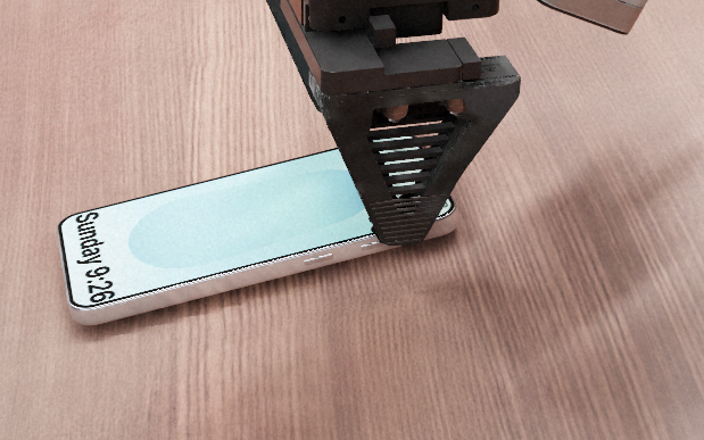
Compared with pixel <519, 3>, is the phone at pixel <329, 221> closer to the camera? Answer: yes
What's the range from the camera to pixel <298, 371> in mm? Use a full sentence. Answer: Pixel <298, 371> sits 562 mm from the camera.
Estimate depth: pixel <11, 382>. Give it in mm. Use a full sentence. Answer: The range from the camera to pixel <11, 382> is 579 mm.
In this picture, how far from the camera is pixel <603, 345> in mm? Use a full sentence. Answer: From where the picture was taken, pixel <603, 345> is about 551 mm away.
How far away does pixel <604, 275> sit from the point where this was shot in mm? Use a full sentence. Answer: Along the camera's viewing axis, pixel <604, 275> is 582 mm out.
